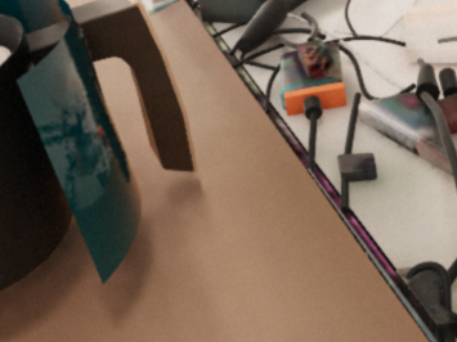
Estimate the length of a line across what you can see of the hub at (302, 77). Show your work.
Physical span ≈ 4.9 cm
Edge pixels: (280, 80), (342, 72)
Span in pixels = sqrt((342 - 280)^2 + (80 - 72)^2) = 63 px
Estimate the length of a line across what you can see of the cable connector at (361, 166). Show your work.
Physical span ≈ 2.3 cm
Edge pixels: (338, 168), (375, 166)
Span in pixels = sqrt((375 - 338)^2 + (168 - 166)^2) = 37 px
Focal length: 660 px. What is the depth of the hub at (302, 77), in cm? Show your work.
Distance = focal length * physical span / span in pixels = 660 * 4.9 / 63 = 51.3 cm
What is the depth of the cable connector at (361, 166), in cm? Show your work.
Distance = focal length * physical span / span in pixels = 660 * 2.3 / 37 = 41.0 cm
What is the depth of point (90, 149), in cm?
34.1
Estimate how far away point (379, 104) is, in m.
0.480
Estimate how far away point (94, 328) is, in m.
0.370
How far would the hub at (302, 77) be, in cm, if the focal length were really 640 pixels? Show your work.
Distance = focal length * physical span / span in pixels = 640 * 4.9 / 63 = 49.8 cm
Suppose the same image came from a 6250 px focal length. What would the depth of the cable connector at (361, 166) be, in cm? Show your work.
Distance = focal length * physical span / span in pixels = 6250 * 2.3 / 37 = 388.5 cm
